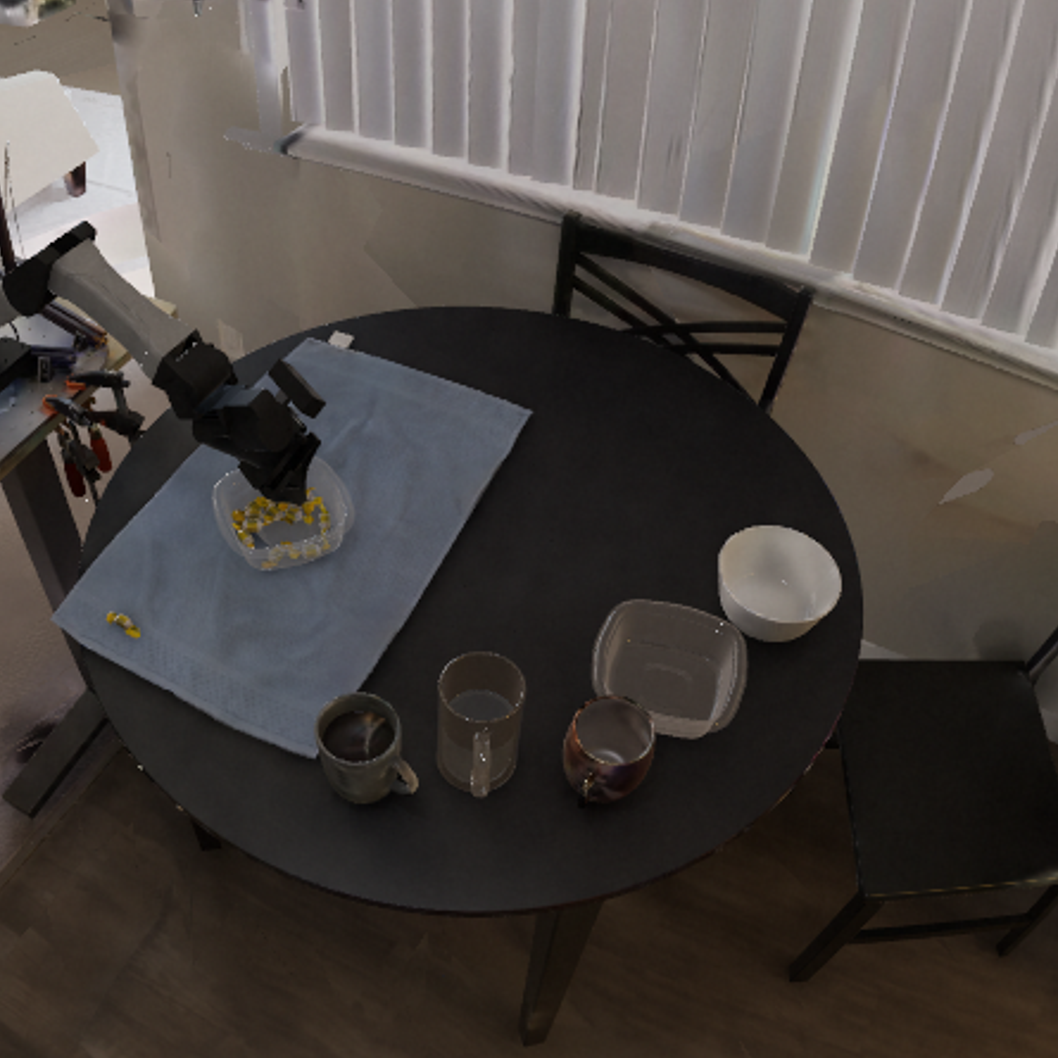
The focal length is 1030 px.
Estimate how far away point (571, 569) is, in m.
1.330
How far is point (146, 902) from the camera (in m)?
1.716
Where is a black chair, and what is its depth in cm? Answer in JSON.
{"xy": [949, 814], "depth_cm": 139.7}
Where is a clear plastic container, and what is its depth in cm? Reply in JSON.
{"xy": [319, 471], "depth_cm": 138.5}
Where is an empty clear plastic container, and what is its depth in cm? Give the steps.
Location: (683, 676)
Endpoints: (594, 643), (743, 692)
Size in pixels = √((743 - 594)² + (692 - 643)²) = 157 px
Physical size ≈ 18.3 cm
Distance from the camera = focal length · physical size / size in pixels = 1030 · 18.3 / 157 = 120.1 cm
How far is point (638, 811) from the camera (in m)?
1.076
